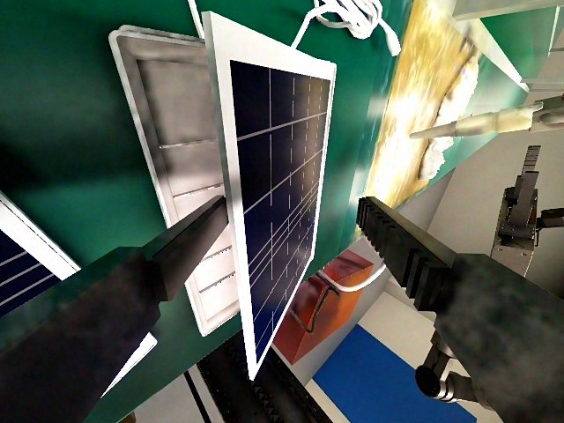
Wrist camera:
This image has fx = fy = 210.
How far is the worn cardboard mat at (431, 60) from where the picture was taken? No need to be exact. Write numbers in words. fourteen inches
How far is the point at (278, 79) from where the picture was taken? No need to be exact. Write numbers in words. four inches
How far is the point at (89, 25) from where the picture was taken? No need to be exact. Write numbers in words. four inches
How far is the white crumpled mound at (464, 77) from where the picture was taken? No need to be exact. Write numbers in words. nineteen inches
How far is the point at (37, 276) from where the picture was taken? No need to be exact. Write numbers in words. four inches
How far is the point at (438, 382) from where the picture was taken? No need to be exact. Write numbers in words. nineteen inches
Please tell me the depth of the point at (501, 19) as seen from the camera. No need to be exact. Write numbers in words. twenty-two inches
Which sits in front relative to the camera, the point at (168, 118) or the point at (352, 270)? the point at (168, 118)
